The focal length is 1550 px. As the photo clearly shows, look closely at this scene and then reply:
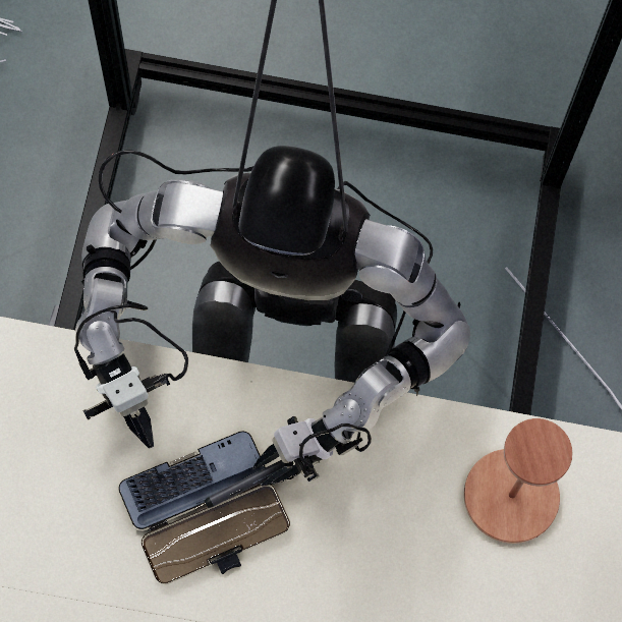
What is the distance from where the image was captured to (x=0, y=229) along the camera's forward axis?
3279 mm

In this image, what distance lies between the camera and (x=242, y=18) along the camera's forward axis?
347.5 cm

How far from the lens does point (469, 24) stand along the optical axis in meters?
3.488

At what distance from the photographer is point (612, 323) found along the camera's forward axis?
3.241 metres

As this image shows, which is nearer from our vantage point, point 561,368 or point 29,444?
point 29,444

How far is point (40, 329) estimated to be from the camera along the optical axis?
7.794ft

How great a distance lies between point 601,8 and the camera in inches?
138.34

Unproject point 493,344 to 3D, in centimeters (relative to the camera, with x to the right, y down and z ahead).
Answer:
(37.9, 7.0, 321.7)

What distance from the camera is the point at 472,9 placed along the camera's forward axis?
11.489 ft

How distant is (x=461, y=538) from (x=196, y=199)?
24.92 inches

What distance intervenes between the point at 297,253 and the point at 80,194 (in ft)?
4.784

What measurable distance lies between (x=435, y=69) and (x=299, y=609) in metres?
1.575

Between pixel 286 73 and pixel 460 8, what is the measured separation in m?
0.429

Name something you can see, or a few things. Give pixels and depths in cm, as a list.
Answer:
- brown wooden stand [510, 497]: 228.5 cm
- screwdriver bit case [227, 462]: 229.1 cm

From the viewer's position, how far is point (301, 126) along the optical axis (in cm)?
338.4

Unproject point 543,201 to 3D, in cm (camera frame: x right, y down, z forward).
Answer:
(47.9, -22.8, 318.8)
